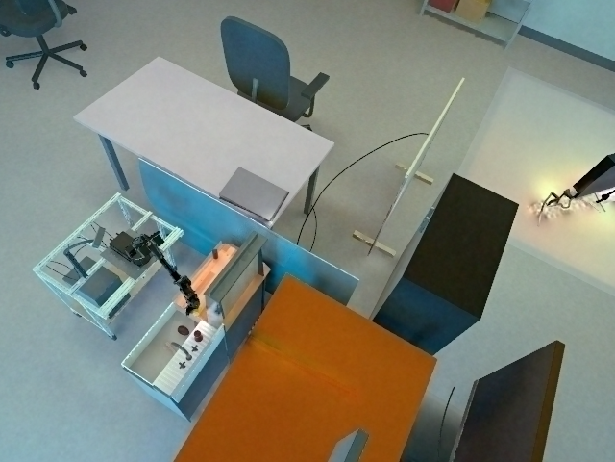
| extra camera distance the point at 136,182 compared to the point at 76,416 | 2.7 ft. |
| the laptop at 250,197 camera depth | 6.9 ft. |
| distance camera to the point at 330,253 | 9.2 ft. |
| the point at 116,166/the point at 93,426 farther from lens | The point at 116,166. |
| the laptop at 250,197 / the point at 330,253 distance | 2.9 ft. |
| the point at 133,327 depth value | 7.8 ft. |
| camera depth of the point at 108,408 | 7.0 ft. |
